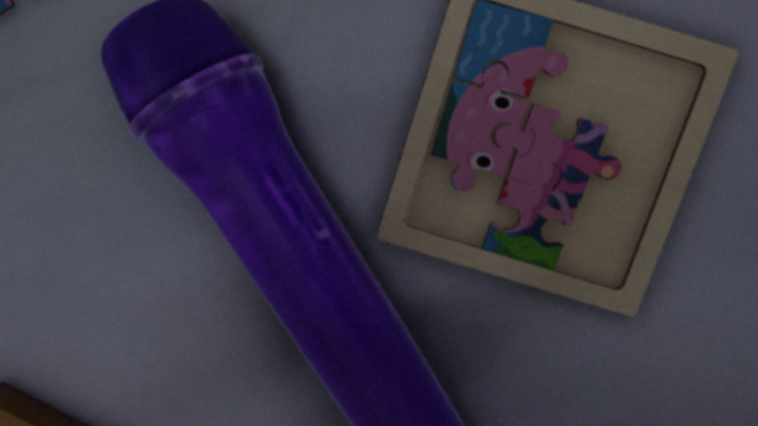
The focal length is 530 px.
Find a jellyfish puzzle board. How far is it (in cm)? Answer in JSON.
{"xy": [629, 88], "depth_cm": 20.4}
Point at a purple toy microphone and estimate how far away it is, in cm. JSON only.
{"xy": [252, 181], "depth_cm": 17.5}
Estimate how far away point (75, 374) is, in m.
0.234
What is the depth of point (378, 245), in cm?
22.0
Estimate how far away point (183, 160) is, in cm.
17.4
